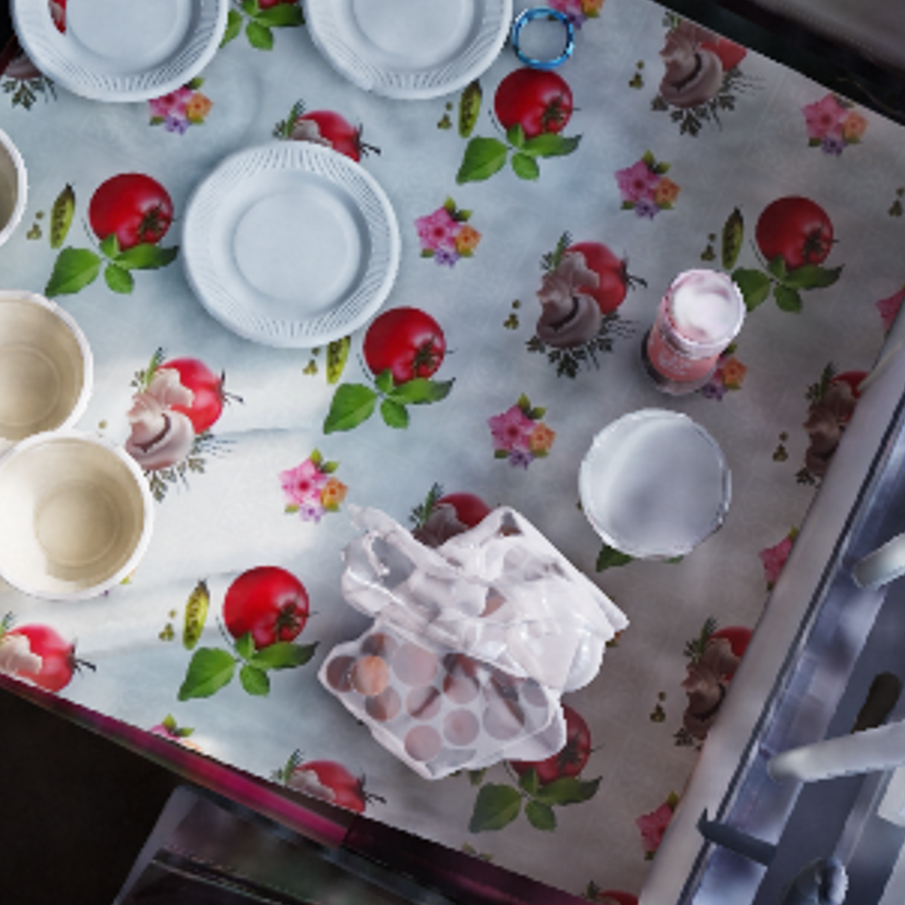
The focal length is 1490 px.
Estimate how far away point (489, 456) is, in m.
1.27
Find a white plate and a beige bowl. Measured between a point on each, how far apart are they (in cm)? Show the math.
White plate: at (292, 241), depth: about 127.0 cm
Beige bowl: at (52, 513), depth: about 121.4 cm
Difference across the image: about 30.0 cm
Depth difference = 127.0 - 121.4 = 5.6 cm
Straight-line distance = sqrt(difference across the image^2 + depth difference^2) = sqrt(30.0^2 + 5.6^2) = 30.5 cm
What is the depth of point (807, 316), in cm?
131.3
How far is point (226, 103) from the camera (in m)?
1.29
